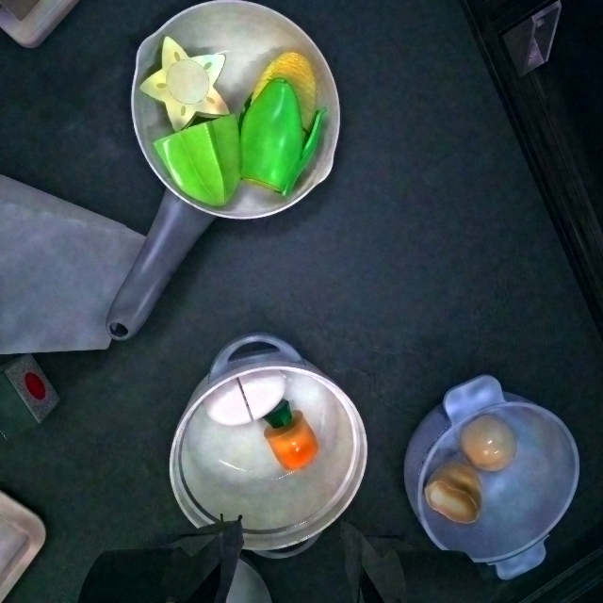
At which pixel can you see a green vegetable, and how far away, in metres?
[266, 162], 0.251 metres

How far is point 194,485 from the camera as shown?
28.4 cm

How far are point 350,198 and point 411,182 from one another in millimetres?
45

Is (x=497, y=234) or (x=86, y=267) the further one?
(x=497, y=234)

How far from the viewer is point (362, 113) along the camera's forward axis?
0.30 m

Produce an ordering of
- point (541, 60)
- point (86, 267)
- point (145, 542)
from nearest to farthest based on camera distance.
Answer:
point (86, 267) → point (541, 60) → point (145, 542)

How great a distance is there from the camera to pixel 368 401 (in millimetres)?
338

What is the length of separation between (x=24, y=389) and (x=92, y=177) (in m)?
0.13

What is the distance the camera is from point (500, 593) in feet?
1.29

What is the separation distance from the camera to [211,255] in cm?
29.8

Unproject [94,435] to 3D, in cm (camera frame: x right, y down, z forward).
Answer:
(-14.0, 9.1, 30.5)

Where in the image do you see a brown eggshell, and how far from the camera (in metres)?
(448, 480), 0.322 metres

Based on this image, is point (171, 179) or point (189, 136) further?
point (171, 179)

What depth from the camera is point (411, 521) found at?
36.3 centimetres

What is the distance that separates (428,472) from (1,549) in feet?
1.01

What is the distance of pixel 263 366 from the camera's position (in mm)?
256

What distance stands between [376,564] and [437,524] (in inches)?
9.42

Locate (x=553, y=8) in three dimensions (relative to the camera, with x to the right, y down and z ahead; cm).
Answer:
(14.6, -17.0, 26.1)

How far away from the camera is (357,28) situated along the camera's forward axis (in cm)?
29.0
